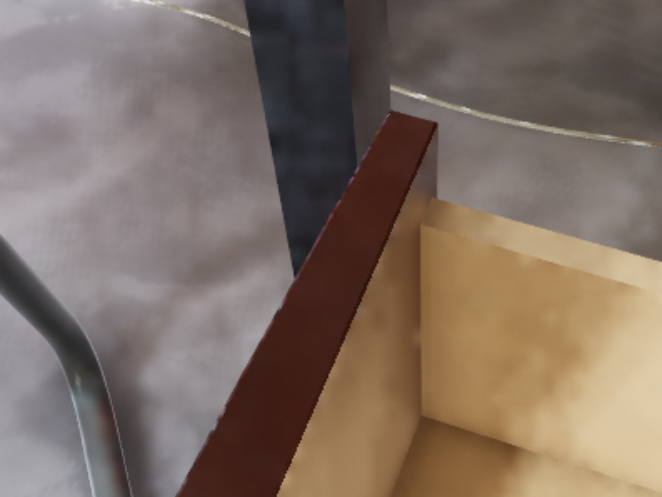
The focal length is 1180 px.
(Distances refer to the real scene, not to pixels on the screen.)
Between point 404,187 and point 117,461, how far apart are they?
0.474 meters

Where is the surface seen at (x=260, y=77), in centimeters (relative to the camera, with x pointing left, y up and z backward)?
(3.5, 8.5, -59.1)

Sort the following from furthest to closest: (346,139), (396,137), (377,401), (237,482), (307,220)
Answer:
(307,220) > (346,139) > (377,401) > (396,137) > (237,482)

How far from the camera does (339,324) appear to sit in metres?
0.288

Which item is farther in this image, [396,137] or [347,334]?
[396,137]

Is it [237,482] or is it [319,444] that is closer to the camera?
[237,482]

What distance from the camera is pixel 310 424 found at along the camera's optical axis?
27.9cm

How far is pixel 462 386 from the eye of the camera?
416mm

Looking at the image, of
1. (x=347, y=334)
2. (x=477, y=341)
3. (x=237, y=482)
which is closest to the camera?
(x=237, y=482)

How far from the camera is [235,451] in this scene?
0.273 meters

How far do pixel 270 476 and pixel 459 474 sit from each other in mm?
182

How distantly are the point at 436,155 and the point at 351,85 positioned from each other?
0.245 metres

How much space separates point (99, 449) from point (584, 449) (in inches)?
15.50

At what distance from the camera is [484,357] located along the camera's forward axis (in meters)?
0.392

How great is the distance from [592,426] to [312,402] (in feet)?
0.524

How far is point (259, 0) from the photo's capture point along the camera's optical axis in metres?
0.543

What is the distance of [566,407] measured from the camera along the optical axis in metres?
0.400

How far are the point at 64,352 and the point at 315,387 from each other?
49.3cm

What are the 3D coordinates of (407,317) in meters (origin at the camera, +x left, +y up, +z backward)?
(-0.024, -0.021, -0.362)

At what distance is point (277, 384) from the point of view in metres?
0.281

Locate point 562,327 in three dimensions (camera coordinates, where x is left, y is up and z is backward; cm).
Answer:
(-7.1, -2.4, -35.6)

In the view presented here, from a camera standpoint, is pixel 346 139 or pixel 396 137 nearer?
pixel 396 137

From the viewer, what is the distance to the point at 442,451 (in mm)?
443
